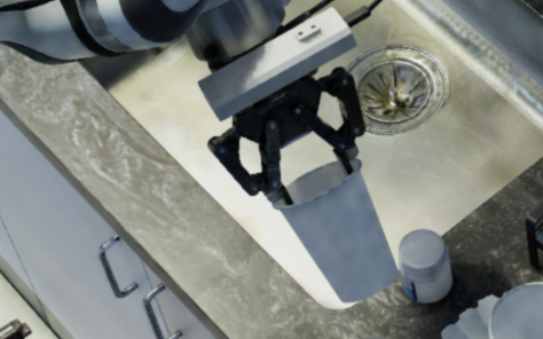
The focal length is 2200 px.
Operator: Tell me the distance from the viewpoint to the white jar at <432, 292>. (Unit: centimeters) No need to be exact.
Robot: 210 centimeters
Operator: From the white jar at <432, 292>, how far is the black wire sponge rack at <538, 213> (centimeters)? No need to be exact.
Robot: 13 centimeters
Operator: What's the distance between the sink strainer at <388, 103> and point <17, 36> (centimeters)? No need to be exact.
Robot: 73 centimeters
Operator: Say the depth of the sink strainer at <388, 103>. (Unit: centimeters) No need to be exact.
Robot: 247 centimeters
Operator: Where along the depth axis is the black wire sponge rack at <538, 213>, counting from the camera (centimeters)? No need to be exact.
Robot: 205 centimeters
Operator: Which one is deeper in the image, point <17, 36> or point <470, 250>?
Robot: Point <470, 250>
